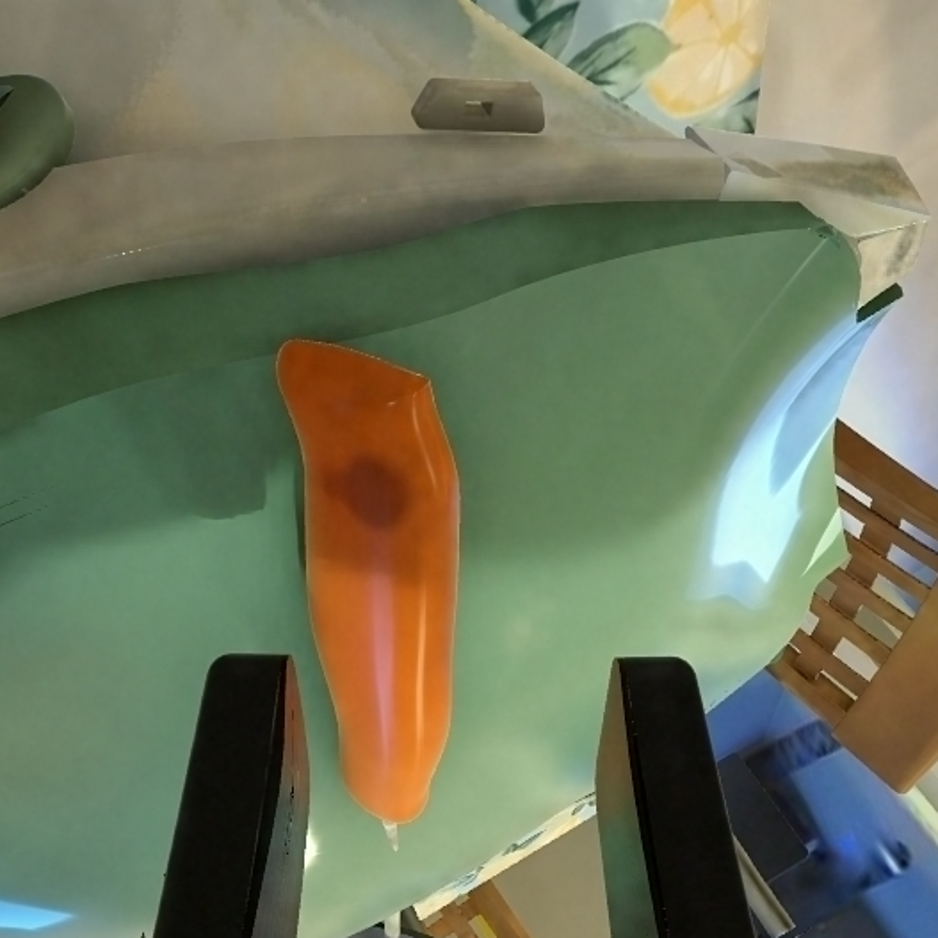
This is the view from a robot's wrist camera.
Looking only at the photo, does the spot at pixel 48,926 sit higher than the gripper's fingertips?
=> No.
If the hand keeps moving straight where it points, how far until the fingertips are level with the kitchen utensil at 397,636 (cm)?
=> Approx. 1.8 centimeters.
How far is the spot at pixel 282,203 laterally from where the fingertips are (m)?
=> For the spot at pixel 282,203: 0.018 meters to the left.
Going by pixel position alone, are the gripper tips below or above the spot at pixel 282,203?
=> The gripper tips appear below the spot at pixel 282,203 in the image.
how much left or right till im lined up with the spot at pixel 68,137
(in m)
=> About 0.041 meters to the left.
